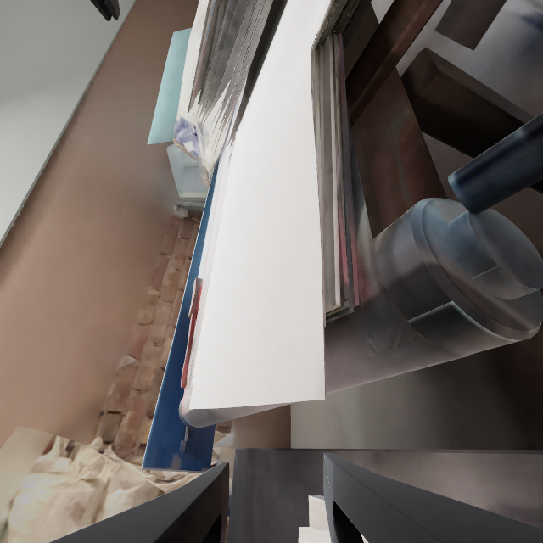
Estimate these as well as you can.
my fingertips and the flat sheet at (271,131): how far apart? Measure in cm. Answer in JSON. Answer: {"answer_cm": 30.0}
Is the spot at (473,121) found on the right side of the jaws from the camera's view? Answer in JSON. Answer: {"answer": true}
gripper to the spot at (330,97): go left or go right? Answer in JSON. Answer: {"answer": "right"}
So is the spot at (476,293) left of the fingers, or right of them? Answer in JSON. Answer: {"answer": "right"}
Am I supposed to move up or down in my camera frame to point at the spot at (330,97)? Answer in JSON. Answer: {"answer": "up"}
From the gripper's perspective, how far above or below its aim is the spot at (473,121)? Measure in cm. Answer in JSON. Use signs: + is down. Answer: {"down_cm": -22.7}
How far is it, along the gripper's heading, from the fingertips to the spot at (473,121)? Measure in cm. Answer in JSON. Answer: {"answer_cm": 19.3}
